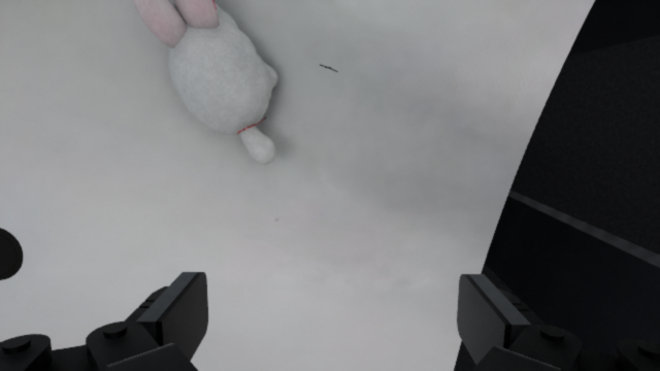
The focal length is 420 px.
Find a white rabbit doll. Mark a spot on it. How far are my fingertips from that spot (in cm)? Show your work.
Where the fingertips would meet: pixel (332, 292), depth: about 14.9 cm
White rabbit doll: pixel (239, 89), depth: about 34.4 cm
Ahead = object depth - fingertip depth = 34.4 - 14.9 = 19.5 cm
Right of the fingertips: about -7.5 cm
Down from the fingertips: about -11.7 cm
Straight-line distance = sqrt(ahead^2 + right^2 + down^2) = sqrt(19.5^2 + (-7.5)^2 + (-11.7)^2) = 23.9 cm
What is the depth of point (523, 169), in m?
1.194
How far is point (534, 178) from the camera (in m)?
1.198
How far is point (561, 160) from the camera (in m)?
1.189
